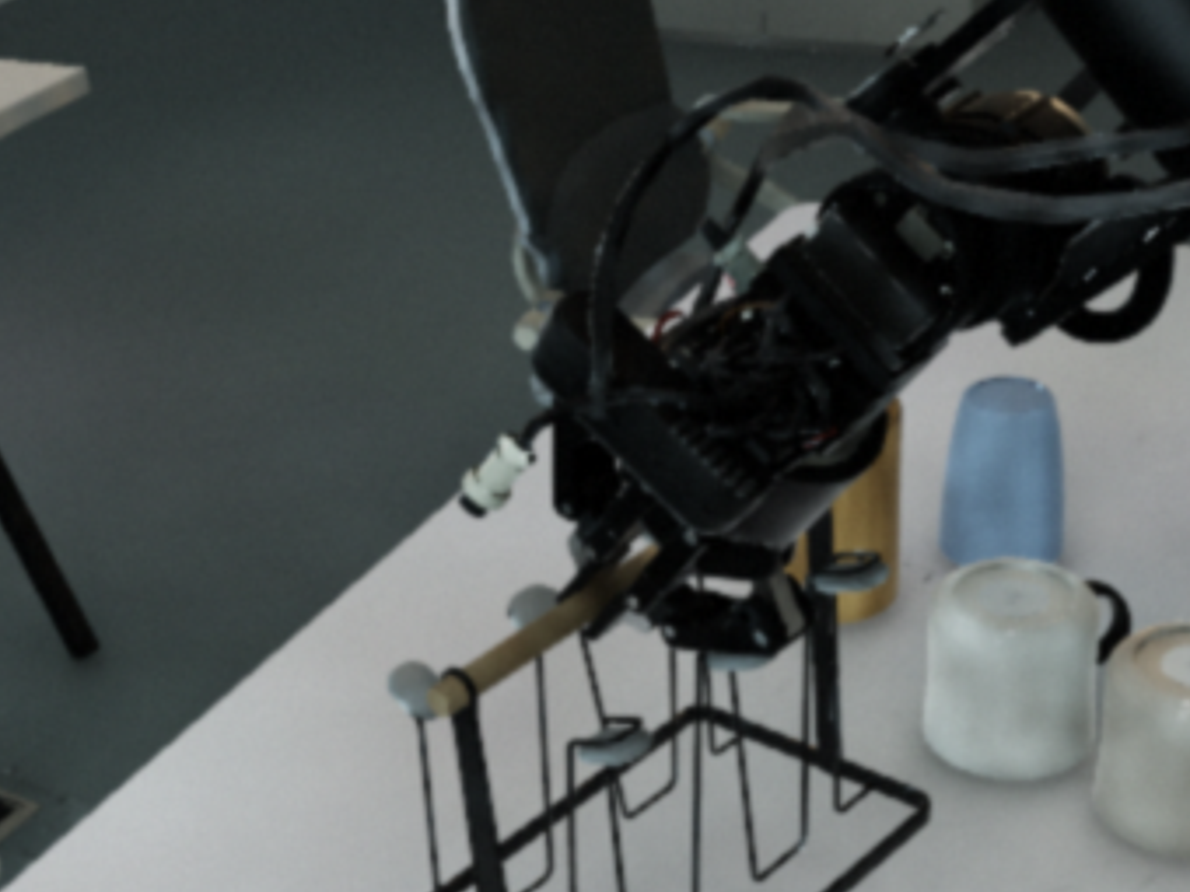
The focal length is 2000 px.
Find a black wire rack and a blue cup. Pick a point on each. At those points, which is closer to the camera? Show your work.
Black wire rack: at (488, 855), depth ~ 81.6 cm
Blue cup: at (988, 432), depth ~ 121.4 cm
Compare the depths: 81.6 < 121.4
Closer: black wire rack
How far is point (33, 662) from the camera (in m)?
2.649
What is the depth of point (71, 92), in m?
2.330
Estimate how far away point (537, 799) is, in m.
1.128
